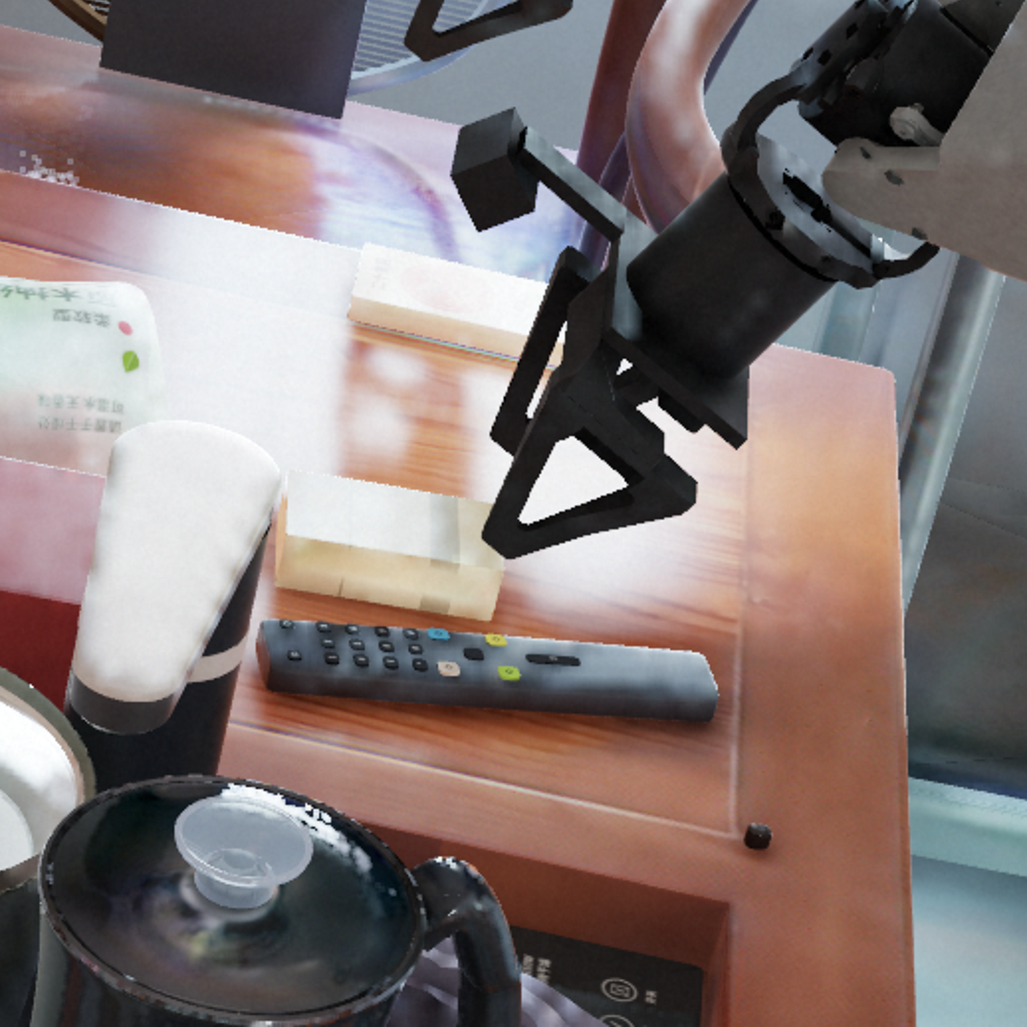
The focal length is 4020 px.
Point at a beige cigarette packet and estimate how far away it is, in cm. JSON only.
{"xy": [439, 548], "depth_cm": 158.7}
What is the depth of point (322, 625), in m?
1.535
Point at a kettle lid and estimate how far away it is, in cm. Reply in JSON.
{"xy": [228, 873], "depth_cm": 117.7}
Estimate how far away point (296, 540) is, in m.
1.572
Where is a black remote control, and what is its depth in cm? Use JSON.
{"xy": [324, 671], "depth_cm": 151.3}
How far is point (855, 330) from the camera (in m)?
2.943
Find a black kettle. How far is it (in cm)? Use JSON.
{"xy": [492, 992], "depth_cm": 125.6}
